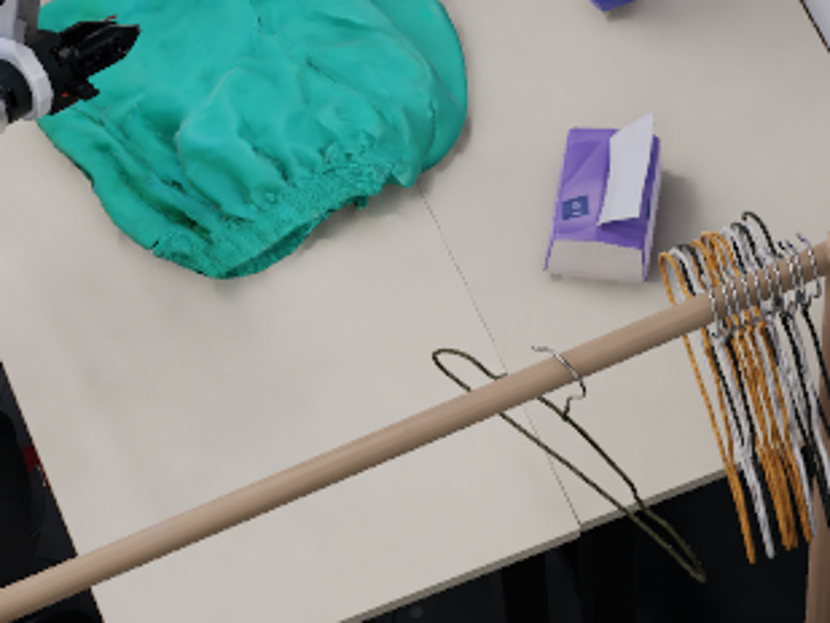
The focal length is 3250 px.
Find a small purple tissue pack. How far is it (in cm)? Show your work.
Position in the image: (589, 200)
Opposite edges: (594, 279), (616, 128)
Size in pixels = √((616 - 594)² + (279 - 128)²) = 153 px
Physical size ≈ 13.4 cm
Distance = focal length · physical size / size in pixels = 3250 · 13.4 / 153 = 284.6 cm
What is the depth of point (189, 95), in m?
2.92
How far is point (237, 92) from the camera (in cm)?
288.6
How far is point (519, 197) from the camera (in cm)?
289.9
